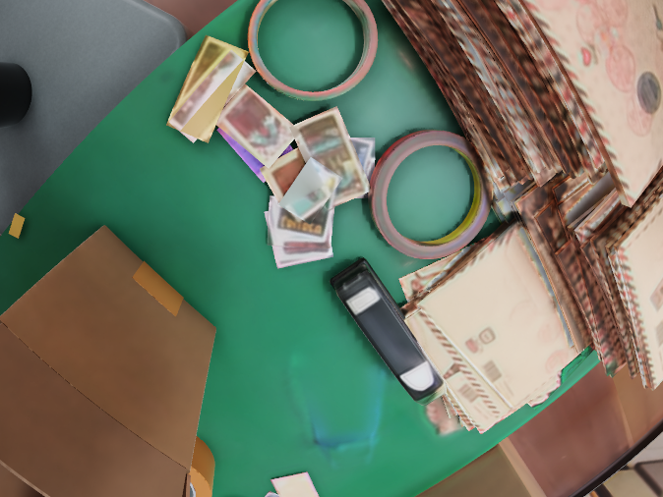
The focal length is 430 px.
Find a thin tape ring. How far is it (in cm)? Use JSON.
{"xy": [379, 218], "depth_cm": 30.9}
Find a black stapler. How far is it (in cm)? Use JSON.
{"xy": [393, 348], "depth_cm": 30.7}
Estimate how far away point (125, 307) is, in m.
0.253
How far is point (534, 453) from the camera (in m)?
1.414
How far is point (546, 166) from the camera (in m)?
0.247
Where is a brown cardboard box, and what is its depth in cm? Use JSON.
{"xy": [97, 392], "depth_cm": 18.1}
